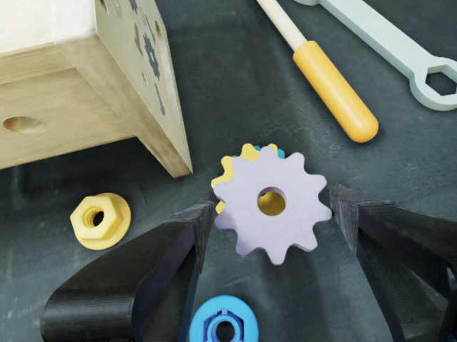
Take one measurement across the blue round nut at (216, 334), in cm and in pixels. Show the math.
True span ≈ 3.4 cm
Edges: (189, 334), (258, 334)
Span in the image = 258 - 189 = 69 px
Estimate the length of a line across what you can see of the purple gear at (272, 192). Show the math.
True span ≈ 5.3 cm
Edges: (271, 147), (274, 264)
Span in the image = sqrt((274 - 271)^2 + (264 - 147)^2) = 117 px
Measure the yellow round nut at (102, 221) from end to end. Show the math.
True span ≈ 3.1 cm
Edges: (94, 195), (110, 246)
Span in the image = sqrt((110 - 94)^2 + (246 - 195)^2) = 53 px
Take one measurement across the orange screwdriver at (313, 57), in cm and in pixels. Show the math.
True span ≈ 1.9 cm
Edges: (299, 68), (322, 51)
Span in the image = sqrt((322 - 299)^2 + (68 - 51)^2) = 29 px
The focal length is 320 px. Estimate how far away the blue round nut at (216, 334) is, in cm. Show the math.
Depth = focal length * true span / span in the image = 320 * 3.4 / 69 = 15.8 cm
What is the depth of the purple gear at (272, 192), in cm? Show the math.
Depth = focal length * true span / span in the image = 320 * 5.3 / 117 = 14.5 cm
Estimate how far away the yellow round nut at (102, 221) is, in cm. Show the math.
Depth = focal length * true span / span in the image = 320 * 3.1 / 53 = 18.7 cm
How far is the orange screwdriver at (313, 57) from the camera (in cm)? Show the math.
Depth = focal length * true span / span in the image = 320 * 1.9 / 29 = 21.0 cm
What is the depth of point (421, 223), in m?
0.10
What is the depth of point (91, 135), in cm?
14.4
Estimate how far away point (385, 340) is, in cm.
16.7
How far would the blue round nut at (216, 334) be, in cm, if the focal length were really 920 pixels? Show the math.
Depth = focal length * true span / span in the image = 920 * 3.4 / 69 = 45.3 cm
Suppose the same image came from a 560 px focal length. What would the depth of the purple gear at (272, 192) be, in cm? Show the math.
Depth = focal length * true span / span in the image = 560 * 5.3 / 117 = 25.4 cm
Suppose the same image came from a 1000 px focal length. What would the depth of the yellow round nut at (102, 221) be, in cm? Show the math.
Depth = focal length * true span / span in the image = 1000 * 3.1 / 53 = 58.5 cm
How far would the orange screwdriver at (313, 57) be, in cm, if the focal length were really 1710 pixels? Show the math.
Depth = focal length * true span / span in the image = 1710 * 1.9 / 29 = 112.0 cm
